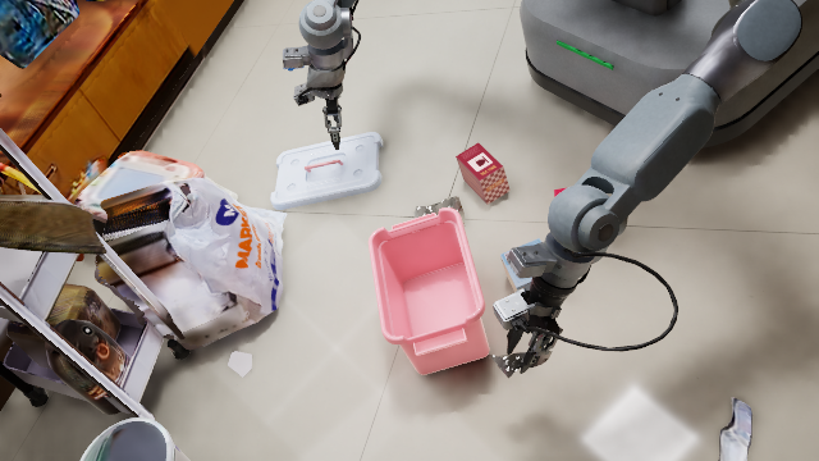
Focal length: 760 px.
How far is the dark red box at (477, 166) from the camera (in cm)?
167.5
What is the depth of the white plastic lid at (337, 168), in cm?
195.8
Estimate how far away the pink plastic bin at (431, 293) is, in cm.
147.5
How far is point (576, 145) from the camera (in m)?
1.712
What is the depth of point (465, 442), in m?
1.329
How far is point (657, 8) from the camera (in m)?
1.488
